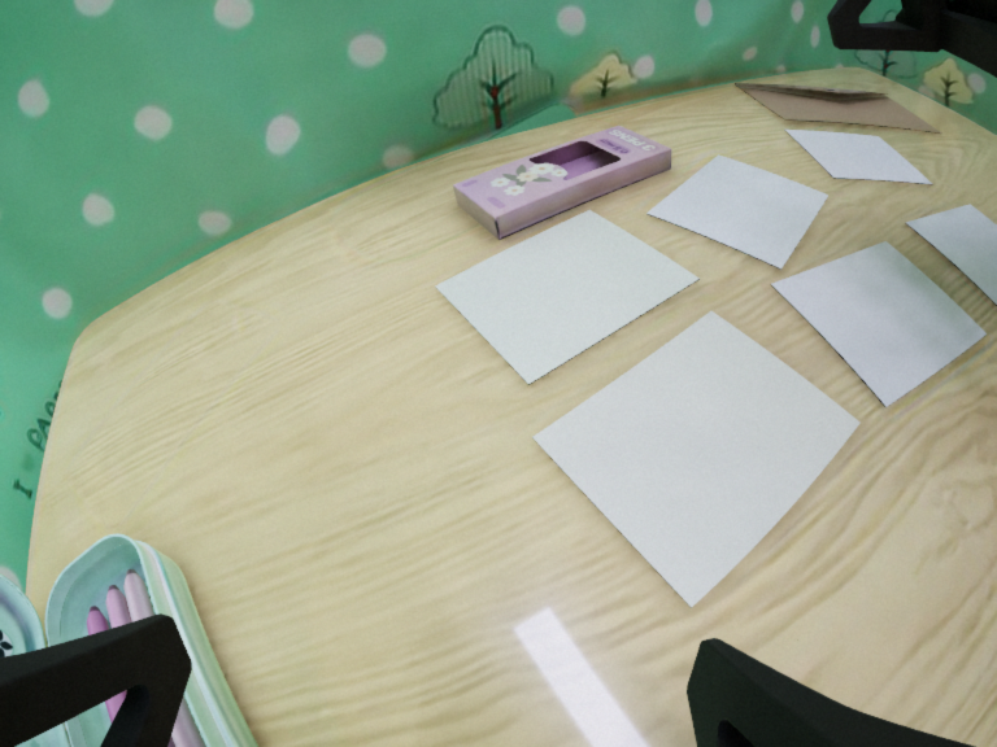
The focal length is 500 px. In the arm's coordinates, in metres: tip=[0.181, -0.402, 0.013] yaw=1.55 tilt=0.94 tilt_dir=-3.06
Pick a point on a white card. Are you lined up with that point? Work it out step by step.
White card: pixel (902, 345)
Going straight down, the gripper lands at: (494, 702)
Gap right in the image ≈ 0.205 m
Gap up in the image ≈ 0.125 m
Image right, in the arm's axes = (cos(yaw), sin(yaw)) = (cos(1.55), sin(1.55)) = (0.021, 1.000)
Image up, in the arm's axes = (-sin(yaw), cos(yaw)) = (-1.000, 0.021)
Move = gap right × image right + gap up × image up = 0.205 × (0.021, 1.000) + 0.125 × (-1.000, 0.021) = (-0.121, 0.208) m
Goal = tip + move = (0.181, -0.402) + (-0.121, 0.208) = (0.060, -0.194) m
Length of the move = √((-0.121)² + 0.208²) = 0.241 m
Lined up (within 0.02 m)? 0.241 ≥ 0.02, so no
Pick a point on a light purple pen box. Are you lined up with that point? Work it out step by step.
Light purple pen box: pixel (547, 187)
Going straight down, the gripper lands at: (494, 702)
Gap right in the image ≈ 0.035 m
Gap up in the image ≈ 0.266 m
Image right, in the arm's axes = (cos(yaw), sin(yaw)) = (cos(1.55), sin(1.55)) = (0.021, 1.000)
Image up, in the arm's axes = (-sin(yaw), cos(yaw)) = (-1.000, 0.021)
Move = gap right × image right + gap up × image up = 0.035 × (0.021, 1.000) + 0.266 × (-1.000, 0.021) = (-0.265, 0.041) m
Goal = tip + move = (0.181, -0.402) + (-0.265, 0.041) = (-0.084, -0.361) m
Length of the move = √((-0.265)² + 0.041²) = 0.268 m
Lined up (within 0.02 m)? 0.268 ≥ 0.02, so no
